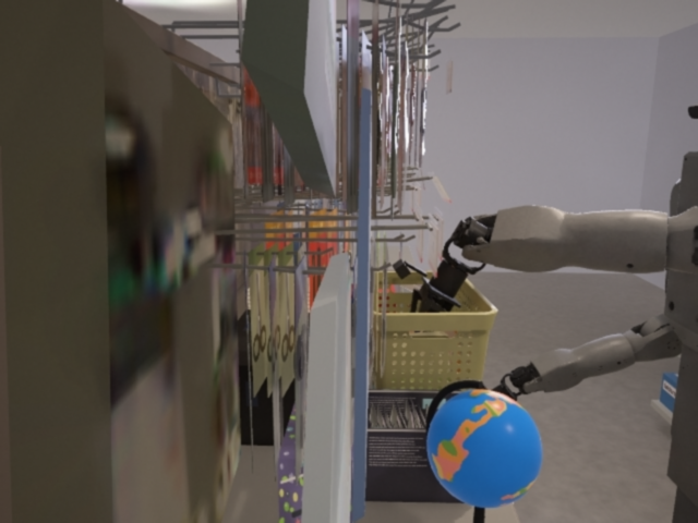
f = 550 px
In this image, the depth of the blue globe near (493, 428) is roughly 59.6 cm.
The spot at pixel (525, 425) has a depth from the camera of 60.9 cm.
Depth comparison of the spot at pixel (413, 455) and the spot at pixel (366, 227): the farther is the spot at pixel (413, 455).
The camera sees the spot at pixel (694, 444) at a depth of 140.9 cm.
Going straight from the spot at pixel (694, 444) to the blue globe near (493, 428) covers 112.8 cm.
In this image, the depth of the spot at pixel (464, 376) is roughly 93.8 cm.
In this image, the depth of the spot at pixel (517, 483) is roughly 59.1 cm.
